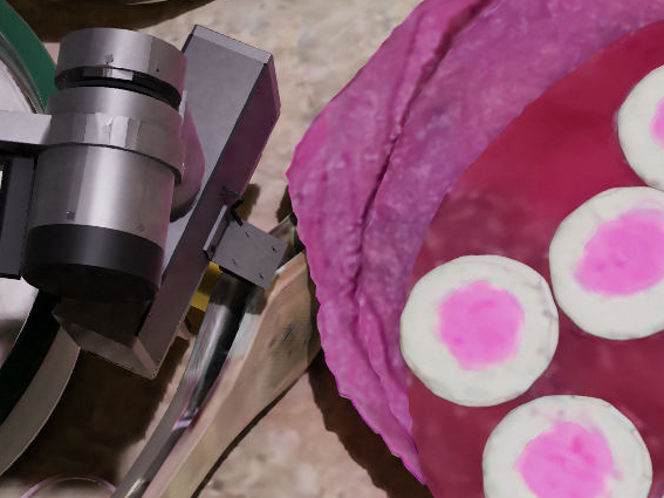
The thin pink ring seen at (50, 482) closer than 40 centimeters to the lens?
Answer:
no
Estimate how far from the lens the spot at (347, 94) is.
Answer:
91.0 centimeters
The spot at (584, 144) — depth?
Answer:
85.6 centimeters
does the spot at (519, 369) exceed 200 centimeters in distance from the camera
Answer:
no
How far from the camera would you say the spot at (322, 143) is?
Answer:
90.1 centimeters
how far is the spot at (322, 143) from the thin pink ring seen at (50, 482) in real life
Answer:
25.7 centimeters
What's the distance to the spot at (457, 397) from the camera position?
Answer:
81.9 centimeters
